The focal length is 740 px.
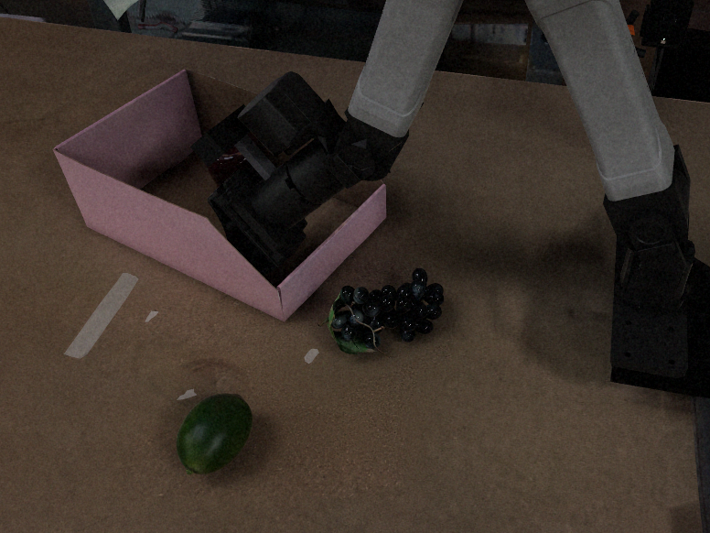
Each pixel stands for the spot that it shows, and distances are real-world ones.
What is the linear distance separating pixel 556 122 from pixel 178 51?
63.4 centimetres

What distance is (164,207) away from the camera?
2.636 ft

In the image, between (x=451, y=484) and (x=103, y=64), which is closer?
(x=451, y=484)

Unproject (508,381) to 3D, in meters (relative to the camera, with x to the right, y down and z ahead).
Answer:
(0.158, 0.118, 0.743)

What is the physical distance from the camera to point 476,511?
0.644 m

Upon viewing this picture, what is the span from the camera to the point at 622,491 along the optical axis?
646mm

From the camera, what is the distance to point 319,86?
117.2 cm

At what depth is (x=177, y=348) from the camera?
803 mm

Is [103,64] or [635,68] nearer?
[635,68]

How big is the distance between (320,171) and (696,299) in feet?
1.364

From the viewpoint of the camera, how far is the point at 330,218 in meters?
0.938

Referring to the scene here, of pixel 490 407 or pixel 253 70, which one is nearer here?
pixel 490 407

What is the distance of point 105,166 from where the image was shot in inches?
36.77

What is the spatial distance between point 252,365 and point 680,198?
451 mm

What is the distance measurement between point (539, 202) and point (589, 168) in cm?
11.0

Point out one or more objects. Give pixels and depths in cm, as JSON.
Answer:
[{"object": "dark grapes", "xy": [360, 303], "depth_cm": 76.0}, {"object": "green fruit", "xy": [204, 434], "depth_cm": 65.9}]

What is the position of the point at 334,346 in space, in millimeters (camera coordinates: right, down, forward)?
(-21, 86, 792)

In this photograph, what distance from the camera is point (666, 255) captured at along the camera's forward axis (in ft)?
2.044
